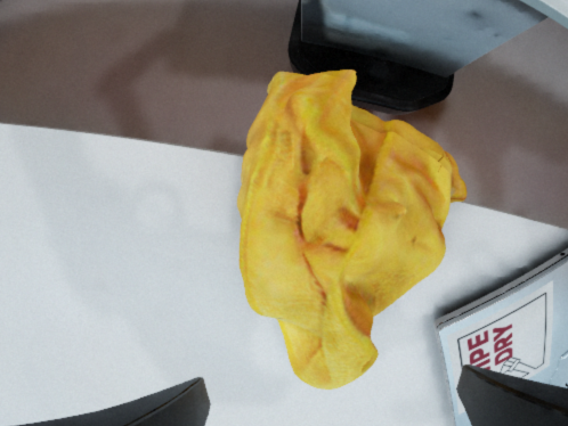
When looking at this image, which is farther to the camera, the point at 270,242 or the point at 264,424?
the point at 264,424

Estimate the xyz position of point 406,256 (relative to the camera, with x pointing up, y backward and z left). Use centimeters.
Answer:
(-2.1, -13.9, -5.8)

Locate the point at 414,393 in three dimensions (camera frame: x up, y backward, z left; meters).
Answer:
(-0.145, -0.201, -0.101)

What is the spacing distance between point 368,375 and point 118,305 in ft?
0.633

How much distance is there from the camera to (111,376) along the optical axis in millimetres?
219

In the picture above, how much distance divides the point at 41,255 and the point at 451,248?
0.311 m

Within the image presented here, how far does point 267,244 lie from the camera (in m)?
0.135

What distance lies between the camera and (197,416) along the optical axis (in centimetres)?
8.2

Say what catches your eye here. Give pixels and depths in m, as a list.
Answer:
- yellow rag [327, 212]: 0.124 m

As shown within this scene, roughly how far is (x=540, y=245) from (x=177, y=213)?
25.7 cm

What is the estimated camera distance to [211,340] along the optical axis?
0.660ft

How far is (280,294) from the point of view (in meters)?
0.134

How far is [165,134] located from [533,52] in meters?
1.350

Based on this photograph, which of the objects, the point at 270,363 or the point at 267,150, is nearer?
the point at 267,150

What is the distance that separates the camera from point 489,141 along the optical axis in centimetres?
85.2

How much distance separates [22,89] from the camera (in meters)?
0.926

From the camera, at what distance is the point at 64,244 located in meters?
0.197

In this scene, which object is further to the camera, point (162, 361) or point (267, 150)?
point (162, 361)
